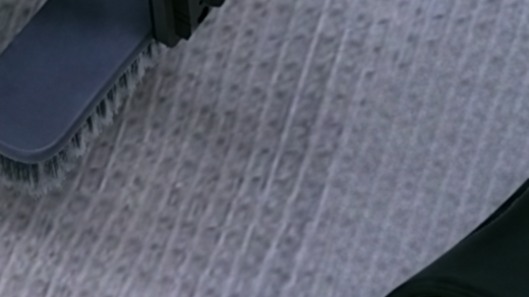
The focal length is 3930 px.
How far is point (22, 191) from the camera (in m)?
1.360
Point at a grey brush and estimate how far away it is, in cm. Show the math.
Pixel: (10, 132)
Edges: (20, 31), (116, 109)
Span in pixels = √((116 − 20)² + (109 − 31)²) = 124 px
Actual span ≈ 4.3 cm
Depth = focal length × actual span ÷ span in pixels = 3930 × 4.3 ÷ 124 = 136.3 cm
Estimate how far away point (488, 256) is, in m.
1.255
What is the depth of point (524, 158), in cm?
134.6
